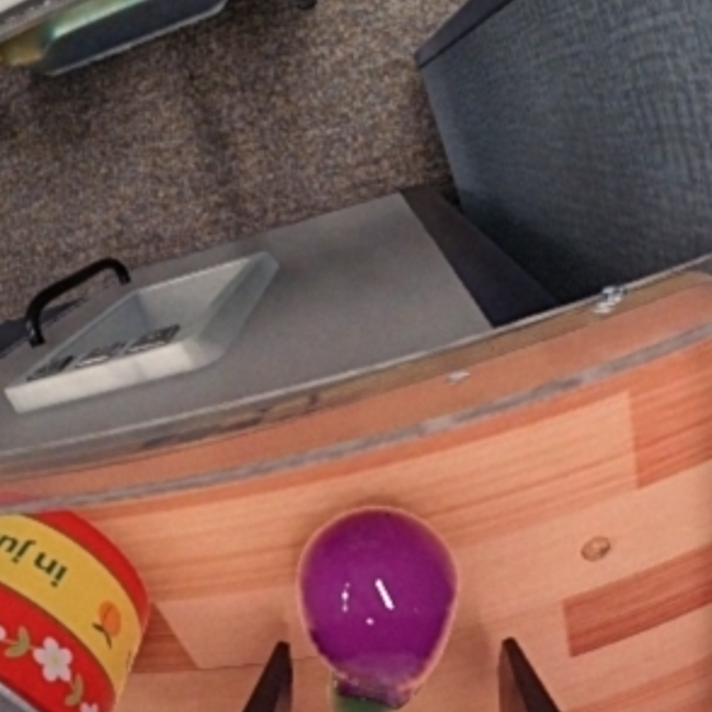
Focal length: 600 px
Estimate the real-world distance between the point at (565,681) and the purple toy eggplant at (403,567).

around 103 mm

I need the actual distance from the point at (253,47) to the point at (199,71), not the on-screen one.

around 64 mm

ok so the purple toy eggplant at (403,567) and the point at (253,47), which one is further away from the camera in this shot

the point at (253,47)

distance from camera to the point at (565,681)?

around 168 mm

